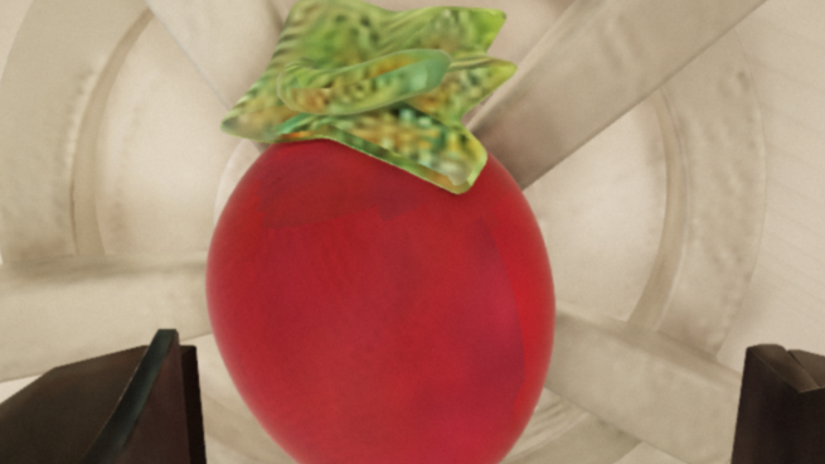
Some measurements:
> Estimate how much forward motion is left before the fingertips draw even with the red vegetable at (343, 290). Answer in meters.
0.017 m
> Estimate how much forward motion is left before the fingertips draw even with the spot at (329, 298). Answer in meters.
0.017 m
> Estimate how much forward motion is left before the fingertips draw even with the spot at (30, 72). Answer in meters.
0.063 m
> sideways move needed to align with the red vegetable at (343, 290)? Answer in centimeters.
1.4 cm to the left
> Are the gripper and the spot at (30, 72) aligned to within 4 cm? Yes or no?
no
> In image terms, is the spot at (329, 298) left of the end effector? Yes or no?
yes
